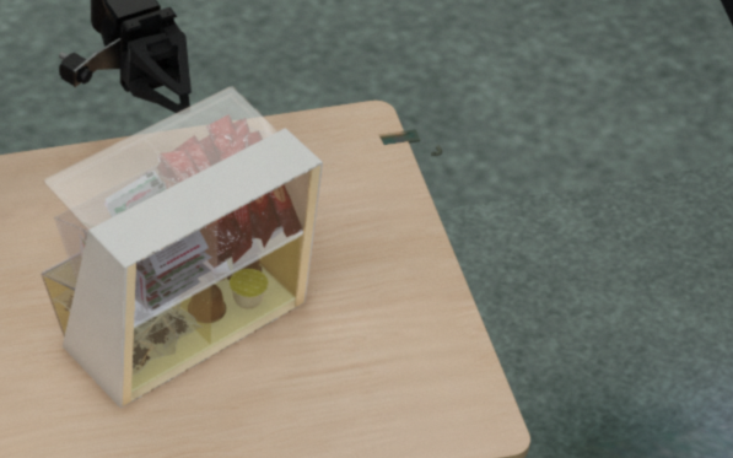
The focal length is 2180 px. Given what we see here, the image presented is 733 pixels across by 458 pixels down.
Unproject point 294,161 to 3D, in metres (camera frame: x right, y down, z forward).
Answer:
(-0.080, -0.075, 2.410)

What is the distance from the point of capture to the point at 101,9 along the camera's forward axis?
2536 millimetres

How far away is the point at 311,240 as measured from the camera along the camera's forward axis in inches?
98.78

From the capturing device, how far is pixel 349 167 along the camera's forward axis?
2764 mm

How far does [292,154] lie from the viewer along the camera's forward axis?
2.417 metres

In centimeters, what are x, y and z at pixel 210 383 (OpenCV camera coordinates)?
(-17.9, 17.8, 250.3)

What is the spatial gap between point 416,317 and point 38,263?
1.507 ft

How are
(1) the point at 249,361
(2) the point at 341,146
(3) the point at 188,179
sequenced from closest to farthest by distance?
1. (3) the point at 188,179
2. (1) the point at 249,361
3. (2) the point at 341,146

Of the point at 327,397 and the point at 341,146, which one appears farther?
the point at 341,146

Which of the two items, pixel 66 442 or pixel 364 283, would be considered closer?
pixel 66 442

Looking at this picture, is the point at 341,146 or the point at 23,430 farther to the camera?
the point at 341,146

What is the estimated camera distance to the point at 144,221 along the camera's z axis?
233.0cm

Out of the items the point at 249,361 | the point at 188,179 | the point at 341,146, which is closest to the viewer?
the point at 188,179

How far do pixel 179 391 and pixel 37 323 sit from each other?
0.643 feet

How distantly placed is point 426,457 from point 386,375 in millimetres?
127

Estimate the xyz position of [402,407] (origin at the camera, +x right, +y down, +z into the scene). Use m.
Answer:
(0.041, 0.204, 2.497)

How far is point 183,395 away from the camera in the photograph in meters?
2.488

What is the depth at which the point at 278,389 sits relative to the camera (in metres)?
2.503

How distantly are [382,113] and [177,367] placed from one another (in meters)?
0.509

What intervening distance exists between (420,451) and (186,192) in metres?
0.398

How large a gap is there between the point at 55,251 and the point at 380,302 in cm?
39.8

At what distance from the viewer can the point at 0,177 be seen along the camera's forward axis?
2.714 metres

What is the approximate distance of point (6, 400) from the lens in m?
2.468
